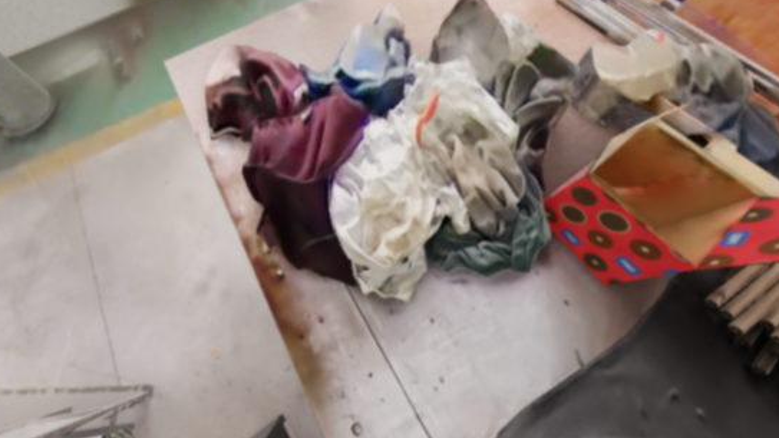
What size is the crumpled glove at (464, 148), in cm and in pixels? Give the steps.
Physical span ≈ 17.7 cm
Opposite edges: (428, 100), (509, 207)
Apparent span = √((509 - 428)² + (207 - 100)²) = 134 px
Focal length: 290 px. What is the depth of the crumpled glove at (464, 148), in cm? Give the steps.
Distance = focal length · physical span / apparent span = 290 · 17.7 / 134 = 38.3 cm
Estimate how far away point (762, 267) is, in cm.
36.7
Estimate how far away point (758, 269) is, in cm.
36.7
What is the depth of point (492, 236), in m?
0.388
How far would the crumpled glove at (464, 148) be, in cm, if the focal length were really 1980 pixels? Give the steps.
Distance = focal length · physical span / apparent span = 1980 · 17.7 / 134 = 261.5 cm
